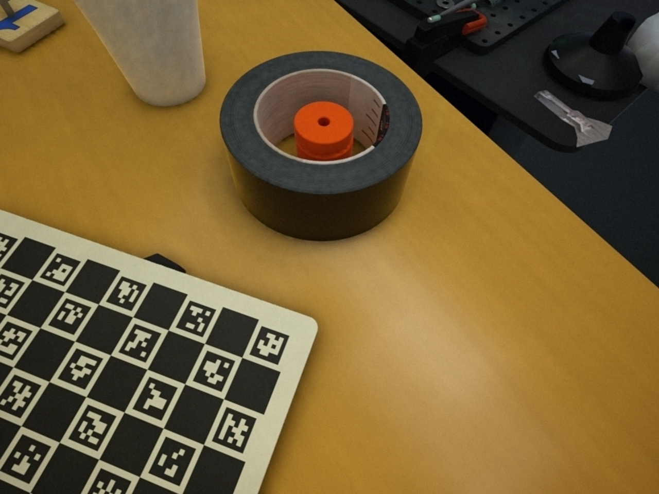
> between the dark tape roll located at (293, 181) and the point at (441, 106) which is further from camera
The point at (441, 106)
> Guess how far the point at (81, 325) is from the lens. Report lengths in cm.
19.9 cm
> The point at (240, 60) or the point at (516, 455): which one is nearer the camera?
The point at (516, 455)
> How long would a straight line from the point at (81, 325) to the dark tape roll located at (293, 181) be in cm?
12.8 cm
